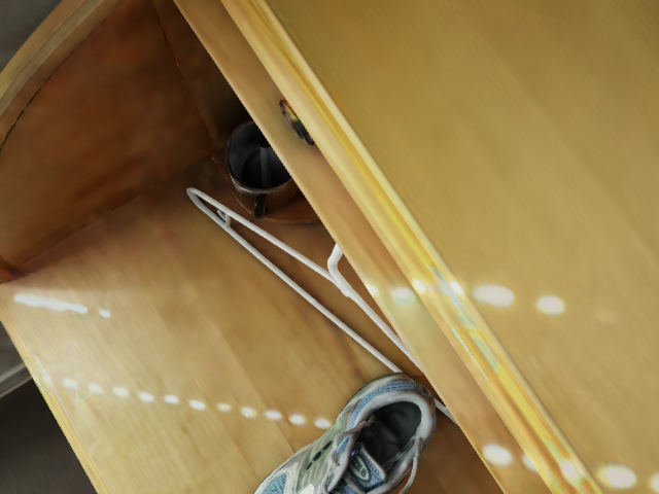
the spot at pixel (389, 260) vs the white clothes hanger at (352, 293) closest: the spot at pixel (389, 260)
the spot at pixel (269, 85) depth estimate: 469 millimeters
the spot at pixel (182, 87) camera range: 672 millimeters
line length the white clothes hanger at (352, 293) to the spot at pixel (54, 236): 339 millimeters
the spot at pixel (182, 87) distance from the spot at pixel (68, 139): 110 millimeters
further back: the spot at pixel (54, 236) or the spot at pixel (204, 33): the spot at pixel (54, 236)
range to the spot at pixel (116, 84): 603 millimeters
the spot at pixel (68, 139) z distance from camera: 635 millimeters
